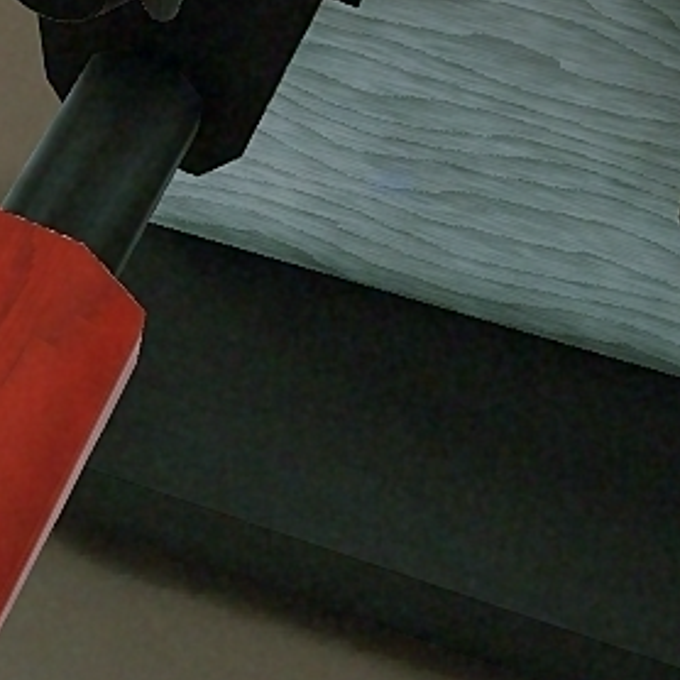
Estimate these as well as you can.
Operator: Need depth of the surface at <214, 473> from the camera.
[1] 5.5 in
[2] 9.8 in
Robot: 2
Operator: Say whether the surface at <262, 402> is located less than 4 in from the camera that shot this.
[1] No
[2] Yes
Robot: 1
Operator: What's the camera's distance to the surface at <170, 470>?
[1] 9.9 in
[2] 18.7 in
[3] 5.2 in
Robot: 1
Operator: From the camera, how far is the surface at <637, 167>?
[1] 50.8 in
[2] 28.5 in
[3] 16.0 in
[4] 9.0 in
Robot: 4
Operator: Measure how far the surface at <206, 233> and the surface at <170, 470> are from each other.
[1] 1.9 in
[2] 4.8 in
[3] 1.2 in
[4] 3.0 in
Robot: 1
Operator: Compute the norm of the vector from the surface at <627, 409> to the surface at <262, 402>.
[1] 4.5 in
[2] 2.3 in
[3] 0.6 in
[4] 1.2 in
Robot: 2
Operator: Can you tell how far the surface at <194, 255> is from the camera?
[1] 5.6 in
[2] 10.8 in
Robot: 2
